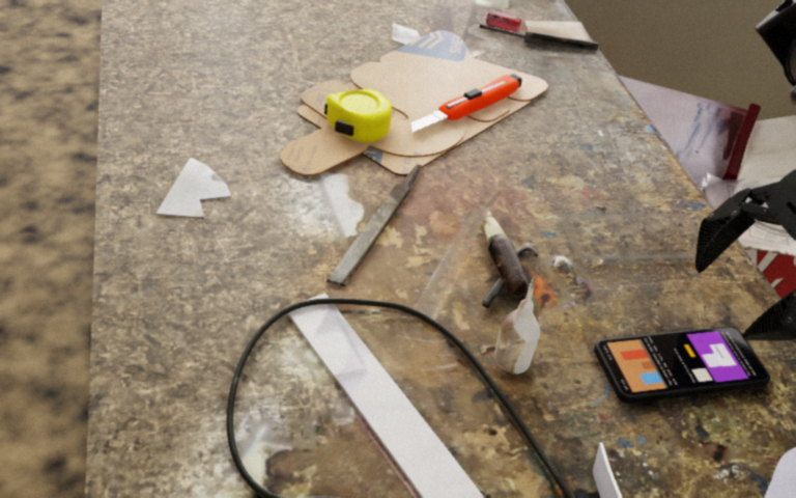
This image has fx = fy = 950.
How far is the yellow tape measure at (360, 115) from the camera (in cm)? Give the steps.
True size ≈ 8.8 cm
Edge pixels: (326, 115), (391, 115)
Apparent size = 391 − 326 = 65 px
Depth = focal length × true size / apparent size = 950 × 8.8 / 65 = 128.6 cm
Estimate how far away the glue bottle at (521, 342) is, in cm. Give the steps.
True size ≈ 3.8 cm
Edge pixels: (498, 335), (535, 347)
Apparent size = √((535 − 498)² + (347 − 335)²) = 39 px
Depth = focal length × true size / apparent size = 950 × 3.8 / 39 = 92.6 cm
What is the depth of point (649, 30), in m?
2.646
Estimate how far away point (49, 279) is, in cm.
101.3
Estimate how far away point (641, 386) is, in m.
0.958
